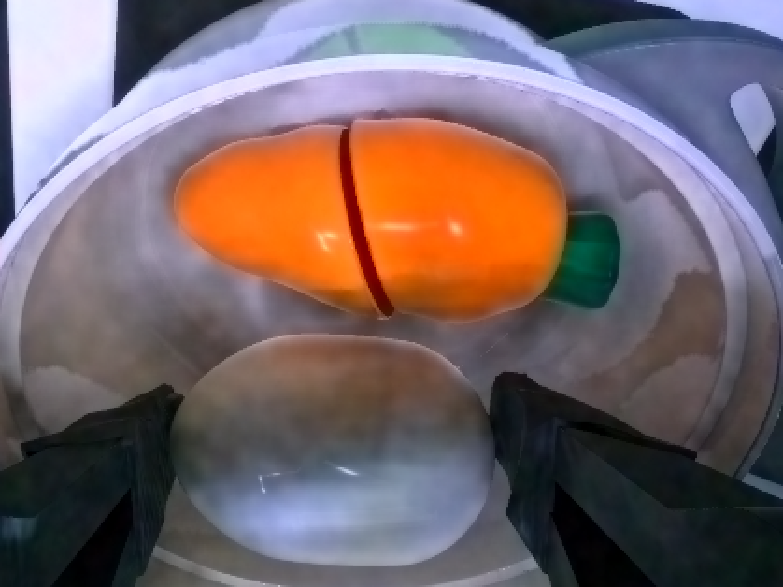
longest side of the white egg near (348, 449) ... 53 millimeters
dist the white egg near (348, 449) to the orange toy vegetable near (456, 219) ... 39 millimeters
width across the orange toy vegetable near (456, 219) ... 32 millimeters
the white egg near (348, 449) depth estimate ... 105 millimeters
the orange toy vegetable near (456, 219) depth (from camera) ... 109 millimeters
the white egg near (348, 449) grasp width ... 36 millimeters
